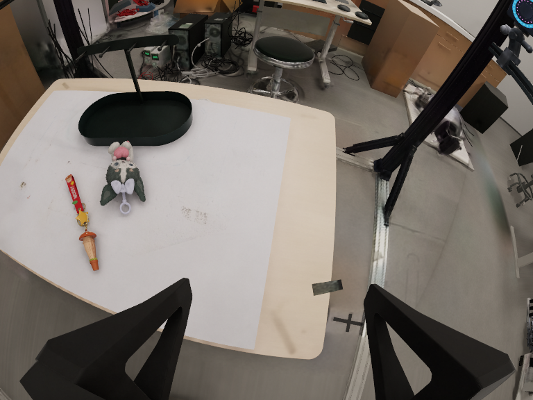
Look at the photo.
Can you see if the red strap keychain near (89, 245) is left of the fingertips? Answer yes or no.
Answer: Yes
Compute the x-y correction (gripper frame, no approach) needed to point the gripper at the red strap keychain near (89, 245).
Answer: Left: 32.1 cm, then down: 11.9 cm
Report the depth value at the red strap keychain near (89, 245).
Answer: 33.1 cm
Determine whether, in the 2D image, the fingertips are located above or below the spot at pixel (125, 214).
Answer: Below
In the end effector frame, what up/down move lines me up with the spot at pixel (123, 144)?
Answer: Up: 2.4 cm
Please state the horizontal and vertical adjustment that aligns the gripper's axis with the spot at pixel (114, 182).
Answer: Left: 28.5 cm, then down: 3.1 cm
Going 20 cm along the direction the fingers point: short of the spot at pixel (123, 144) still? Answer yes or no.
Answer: Yes
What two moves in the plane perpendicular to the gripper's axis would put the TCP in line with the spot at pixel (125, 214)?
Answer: Left: 27.6 cm, then down: 9.2 cm
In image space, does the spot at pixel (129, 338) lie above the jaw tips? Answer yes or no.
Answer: No
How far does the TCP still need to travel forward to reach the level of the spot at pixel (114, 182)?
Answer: 24.5 cm
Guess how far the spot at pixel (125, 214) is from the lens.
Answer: 38.5 cm
